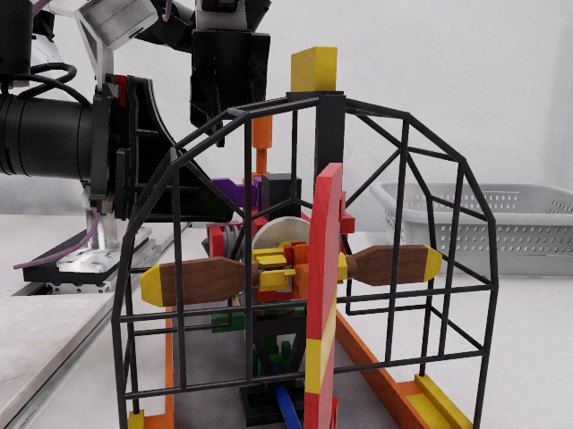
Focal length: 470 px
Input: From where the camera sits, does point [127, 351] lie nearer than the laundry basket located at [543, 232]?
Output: yes
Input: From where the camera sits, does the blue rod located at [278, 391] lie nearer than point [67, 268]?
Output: yes
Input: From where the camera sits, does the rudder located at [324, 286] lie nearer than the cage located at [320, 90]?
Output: yes
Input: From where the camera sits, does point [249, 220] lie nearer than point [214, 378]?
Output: yes
